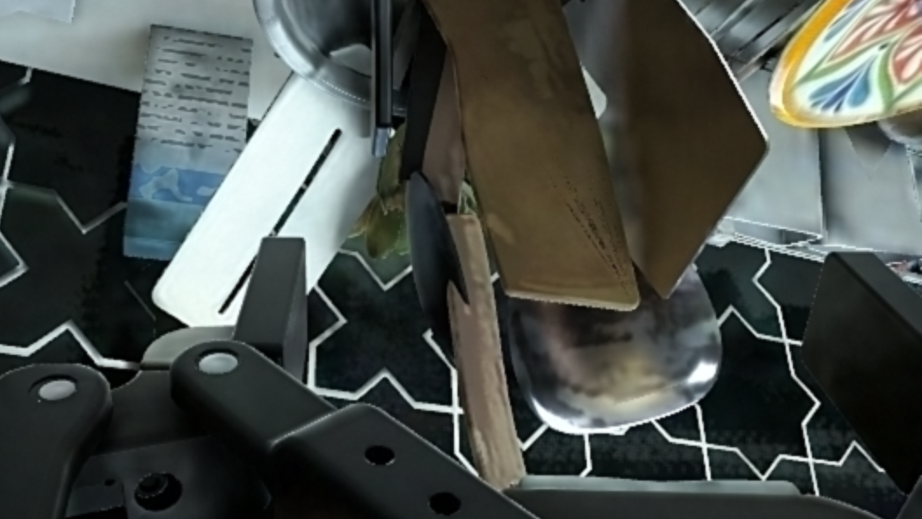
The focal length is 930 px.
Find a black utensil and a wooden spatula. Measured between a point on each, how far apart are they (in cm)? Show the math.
Black utensil: pixel (428, 259), depth ≈ 38.7 cm
Wooden spatula: pixel (543, 128), depth ≈ 32.3 cm
Offset in the image plane ≈ 5.7 cm
Depth offset = 38.7 - 32.3 = 6.4 cm
Distance = √(offset in the image plane² + depth offset²) = √(5.7² + 6.4²) = 8.6 cm
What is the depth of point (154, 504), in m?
0.114
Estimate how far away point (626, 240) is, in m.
0.309
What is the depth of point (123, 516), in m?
0.114
